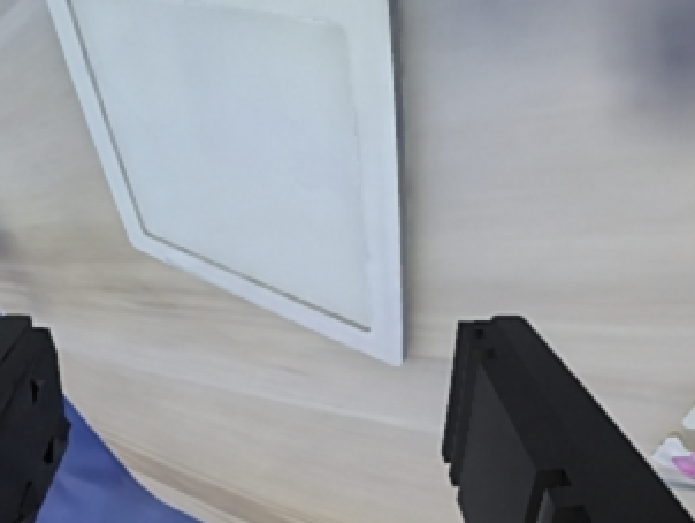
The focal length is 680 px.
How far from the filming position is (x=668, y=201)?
4.54 inches

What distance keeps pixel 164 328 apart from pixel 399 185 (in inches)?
6.56

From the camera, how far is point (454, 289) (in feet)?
0.536

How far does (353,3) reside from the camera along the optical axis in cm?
12.0

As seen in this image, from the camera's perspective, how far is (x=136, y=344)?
312 mm

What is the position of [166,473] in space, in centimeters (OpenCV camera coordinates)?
(-12.4, 14.9, 44.8)

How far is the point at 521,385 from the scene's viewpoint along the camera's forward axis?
2.17 inches

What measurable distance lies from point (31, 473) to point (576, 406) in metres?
0.048

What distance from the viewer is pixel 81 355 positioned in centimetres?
38.3

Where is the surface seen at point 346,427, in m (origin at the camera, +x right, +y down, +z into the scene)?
(0.000, 0.060, 0.243)

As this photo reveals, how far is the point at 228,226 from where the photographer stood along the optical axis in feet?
0.640

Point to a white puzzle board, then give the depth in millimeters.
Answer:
[205,157], 180 millimeters

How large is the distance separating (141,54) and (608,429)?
0.503ft

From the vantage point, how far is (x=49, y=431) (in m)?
0.062
